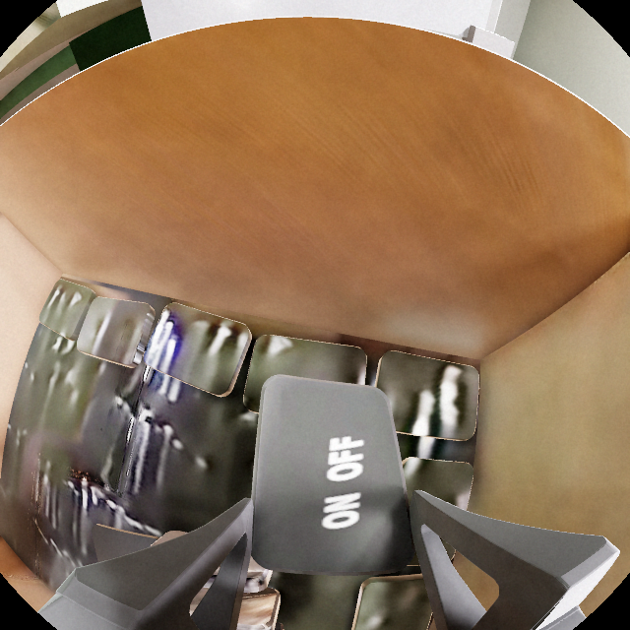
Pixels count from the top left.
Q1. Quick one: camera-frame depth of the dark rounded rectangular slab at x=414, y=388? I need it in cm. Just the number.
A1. 20

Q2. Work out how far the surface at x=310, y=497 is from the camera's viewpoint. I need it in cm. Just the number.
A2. 9

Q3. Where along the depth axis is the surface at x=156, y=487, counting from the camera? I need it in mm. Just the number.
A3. 173

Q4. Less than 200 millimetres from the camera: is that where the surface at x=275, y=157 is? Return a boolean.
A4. true

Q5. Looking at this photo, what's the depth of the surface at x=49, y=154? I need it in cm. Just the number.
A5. 9

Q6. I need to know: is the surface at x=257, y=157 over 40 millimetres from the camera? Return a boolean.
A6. true

